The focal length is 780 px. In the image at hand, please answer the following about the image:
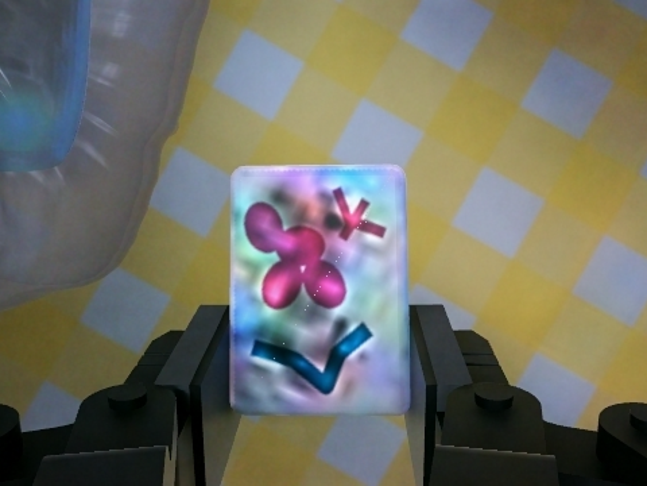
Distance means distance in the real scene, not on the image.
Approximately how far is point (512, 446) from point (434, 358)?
0.03 meters

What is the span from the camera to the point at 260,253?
131 mm

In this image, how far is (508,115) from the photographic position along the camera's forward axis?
308 mm

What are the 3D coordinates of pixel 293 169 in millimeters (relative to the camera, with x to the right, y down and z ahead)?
(-5, -12, 132)

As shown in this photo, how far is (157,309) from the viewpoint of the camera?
31.7 centimetres

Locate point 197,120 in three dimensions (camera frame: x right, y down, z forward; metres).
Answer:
(-0.050, -0.049, 0.315)

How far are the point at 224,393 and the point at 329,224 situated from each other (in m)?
0.03

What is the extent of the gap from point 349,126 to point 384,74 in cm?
2.5

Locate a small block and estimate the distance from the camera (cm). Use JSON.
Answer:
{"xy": [286, 267], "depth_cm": 13.1}

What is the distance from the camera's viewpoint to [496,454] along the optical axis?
0.08m

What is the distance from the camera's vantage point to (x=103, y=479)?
7.5 centimetres

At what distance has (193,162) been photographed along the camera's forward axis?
1.034 ft

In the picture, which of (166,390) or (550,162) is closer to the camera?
(166,390)

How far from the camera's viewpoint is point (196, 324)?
13.1 cm

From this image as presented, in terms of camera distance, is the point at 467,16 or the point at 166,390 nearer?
the point at 166,390

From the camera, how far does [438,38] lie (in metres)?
0.31

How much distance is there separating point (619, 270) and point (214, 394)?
23.0cm

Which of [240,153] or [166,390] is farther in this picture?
[240,153]
